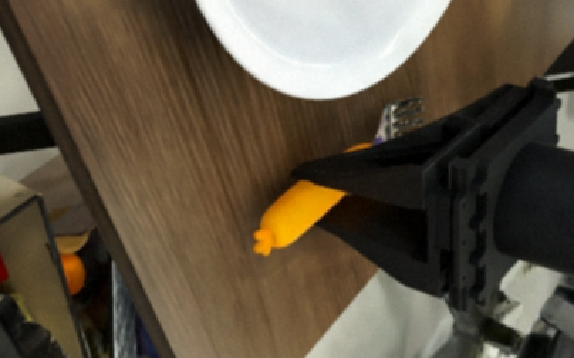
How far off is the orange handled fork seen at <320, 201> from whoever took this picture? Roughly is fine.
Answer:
19 in
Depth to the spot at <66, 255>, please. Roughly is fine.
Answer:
45 in
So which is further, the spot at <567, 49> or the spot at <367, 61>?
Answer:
The spot at <567, 49>
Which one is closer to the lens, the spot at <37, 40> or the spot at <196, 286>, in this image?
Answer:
The spot at <37, 40>
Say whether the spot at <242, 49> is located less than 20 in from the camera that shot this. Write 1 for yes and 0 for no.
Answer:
1
